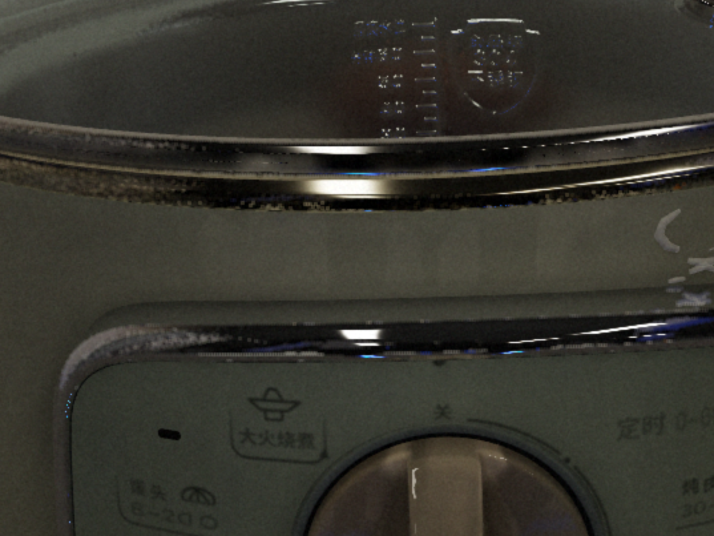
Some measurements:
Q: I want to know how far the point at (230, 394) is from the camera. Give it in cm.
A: 14.6 cm
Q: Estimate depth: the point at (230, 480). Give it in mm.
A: 150 mm
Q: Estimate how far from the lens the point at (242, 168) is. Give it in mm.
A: 143 mm
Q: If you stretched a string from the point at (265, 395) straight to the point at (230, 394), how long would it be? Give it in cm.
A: 0.5 cm
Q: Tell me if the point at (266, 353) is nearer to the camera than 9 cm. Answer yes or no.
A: no
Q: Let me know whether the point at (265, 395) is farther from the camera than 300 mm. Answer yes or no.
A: no
